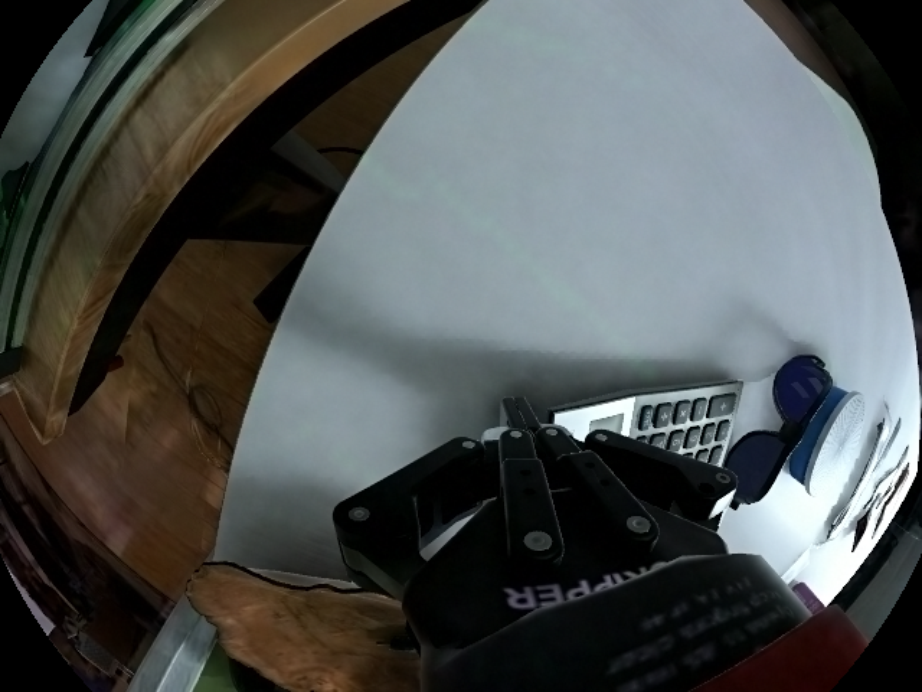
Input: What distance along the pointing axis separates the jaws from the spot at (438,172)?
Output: 0.3 in
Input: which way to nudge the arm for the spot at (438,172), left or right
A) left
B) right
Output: A
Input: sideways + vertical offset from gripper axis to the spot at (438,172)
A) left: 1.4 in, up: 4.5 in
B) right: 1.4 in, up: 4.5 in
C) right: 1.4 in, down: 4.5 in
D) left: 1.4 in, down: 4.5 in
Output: A
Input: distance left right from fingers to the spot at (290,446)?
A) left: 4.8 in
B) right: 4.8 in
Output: A
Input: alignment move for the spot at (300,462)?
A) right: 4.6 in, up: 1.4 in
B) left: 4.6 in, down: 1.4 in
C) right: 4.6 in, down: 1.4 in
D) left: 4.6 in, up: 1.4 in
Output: B
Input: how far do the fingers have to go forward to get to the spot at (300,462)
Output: 0.3 in
